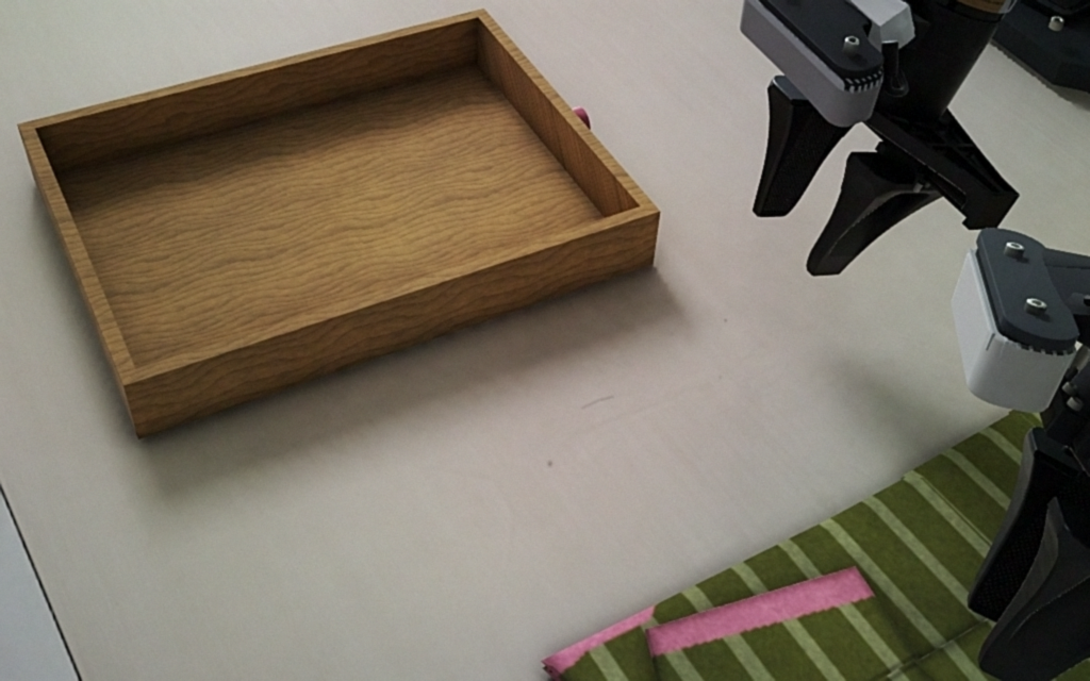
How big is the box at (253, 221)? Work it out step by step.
True size ≈ 29.6 cm
Opposite edges: (75, 282), (583, 109)
Size in pixels = √((583 − 75)² + (282 − 109)²) = 537 px
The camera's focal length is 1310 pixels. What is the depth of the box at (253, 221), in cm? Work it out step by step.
Depth = focal length × true size ÷ size in pixels = 1310 × 29.6 ÷ 537 = 72.2 cm
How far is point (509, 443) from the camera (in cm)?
63.7
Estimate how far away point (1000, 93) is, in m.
0.857
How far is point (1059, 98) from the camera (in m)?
0.856
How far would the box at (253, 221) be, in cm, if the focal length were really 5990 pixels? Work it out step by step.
Depth = focal length × true size ÷ size in pixels = 5990 × 29.6 ÷ 537 = 330.2 cm
